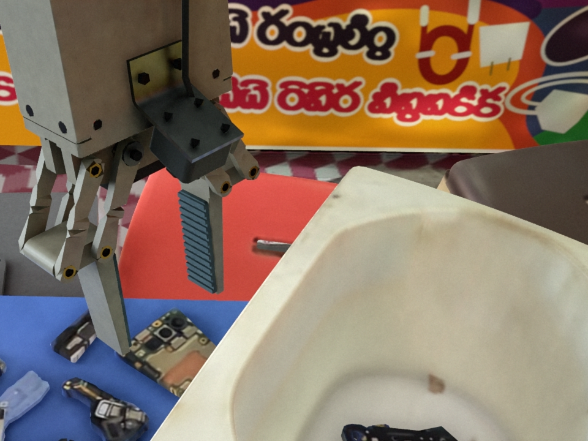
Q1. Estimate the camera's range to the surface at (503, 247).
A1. 37.5 cm

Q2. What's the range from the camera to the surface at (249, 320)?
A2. 30.5 cm

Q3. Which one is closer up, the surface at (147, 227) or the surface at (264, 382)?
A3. The surface at (264, 382)

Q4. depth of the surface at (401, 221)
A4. 36.7 cm

